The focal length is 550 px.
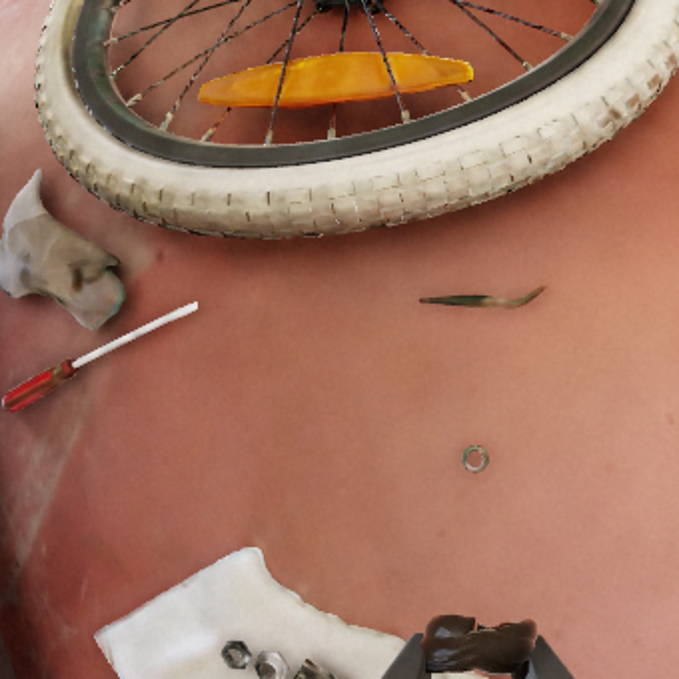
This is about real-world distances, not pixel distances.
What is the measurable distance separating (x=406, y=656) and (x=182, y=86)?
0.33m

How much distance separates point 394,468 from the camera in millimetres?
247

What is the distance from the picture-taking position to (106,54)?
29.6 centimetres

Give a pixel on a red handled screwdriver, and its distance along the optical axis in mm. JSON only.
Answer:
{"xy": [56, 376], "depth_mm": 287}

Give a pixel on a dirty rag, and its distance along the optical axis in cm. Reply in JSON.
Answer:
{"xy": [48, 266], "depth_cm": 27.2}

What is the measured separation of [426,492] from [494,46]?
241mm

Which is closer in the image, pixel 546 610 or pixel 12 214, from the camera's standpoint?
pixel 546 610

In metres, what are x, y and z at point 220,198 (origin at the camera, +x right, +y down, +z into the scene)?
(-0.051, -0.061, 0.230)

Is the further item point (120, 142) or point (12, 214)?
point (12, 214)

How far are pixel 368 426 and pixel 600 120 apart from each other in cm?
17.1

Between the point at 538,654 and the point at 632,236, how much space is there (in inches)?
8.75

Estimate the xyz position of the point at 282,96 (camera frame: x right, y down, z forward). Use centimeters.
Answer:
(-3.2, -11.7, 25.2)

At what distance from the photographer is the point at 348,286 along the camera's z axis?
266mm

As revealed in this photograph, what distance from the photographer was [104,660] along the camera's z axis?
268 mm

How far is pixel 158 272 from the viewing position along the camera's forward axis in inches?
11.52

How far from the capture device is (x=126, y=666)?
0.26 m

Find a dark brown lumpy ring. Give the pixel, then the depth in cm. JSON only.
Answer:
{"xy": [454, 640], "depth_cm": 7.9}

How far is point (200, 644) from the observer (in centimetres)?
25.3

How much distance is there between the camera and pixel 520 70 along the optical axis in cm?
26.9
